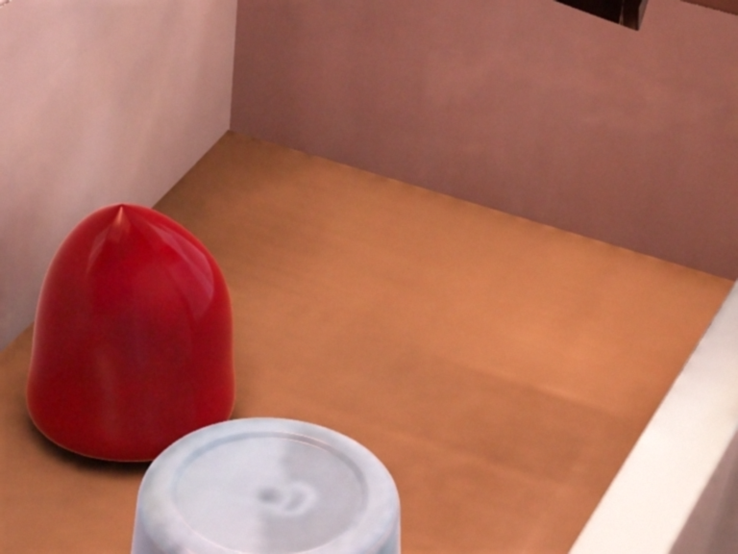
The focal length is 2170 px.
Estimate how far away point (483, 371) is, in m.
0.46
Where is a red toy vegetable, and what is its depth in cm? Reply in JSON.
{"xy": [132, 355], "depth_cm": 41.3}
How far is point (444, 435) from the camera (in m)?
0.44
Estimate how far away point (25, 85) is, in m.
0.43
